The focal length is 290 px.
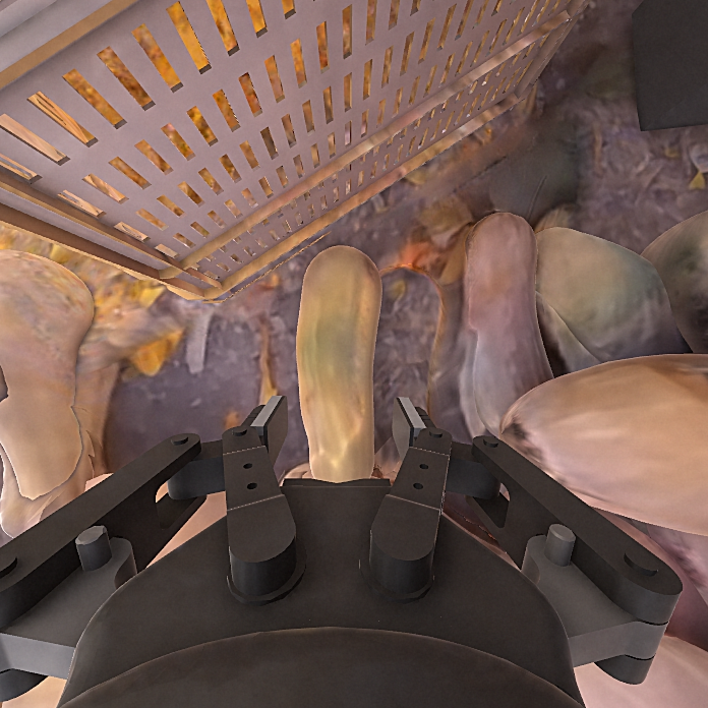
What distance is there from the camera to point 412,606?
4.8cm

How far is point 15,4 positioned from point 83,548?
167 mm

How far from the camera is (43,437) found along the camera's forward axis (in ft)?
1.003

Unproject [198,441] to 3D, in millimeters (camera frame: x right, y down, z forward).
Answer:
(-53, 31, 99)

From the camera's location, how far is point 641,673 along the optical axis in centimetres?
5.5

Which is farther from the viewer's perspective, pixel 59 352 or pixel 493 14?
pixel 59 352

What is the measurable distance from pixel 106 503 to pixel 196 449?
0.096ft

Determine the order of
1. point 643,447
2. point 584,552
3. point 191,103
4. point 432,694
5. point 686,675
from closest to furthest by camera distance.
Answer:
point 432,694, point 584,552, point 191,103, point 643,447, point 686,675

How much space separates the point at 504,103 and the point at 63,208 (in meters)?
0.438

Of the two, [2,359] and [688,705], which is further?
[2,359]

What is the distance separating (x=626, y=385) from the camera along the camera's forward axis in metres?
0.212

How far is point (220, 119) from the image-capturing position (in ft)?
0.567

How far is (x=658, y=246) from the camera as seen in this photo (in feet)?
0.953

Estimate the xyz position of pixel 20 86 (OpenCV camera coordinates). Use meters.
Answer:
(-0.126, -0.100, 0.116)

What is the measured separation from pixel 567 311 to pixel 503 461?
0.300 m

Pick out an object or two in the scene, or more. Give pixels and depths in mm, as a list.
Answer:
- tan squash [5, 306]: 265 mm
- loose squash [509, 296]: 312 mm

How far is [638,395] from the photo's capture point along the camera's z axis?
202 mm

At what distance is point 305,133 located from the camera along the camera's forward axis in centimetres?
22.0
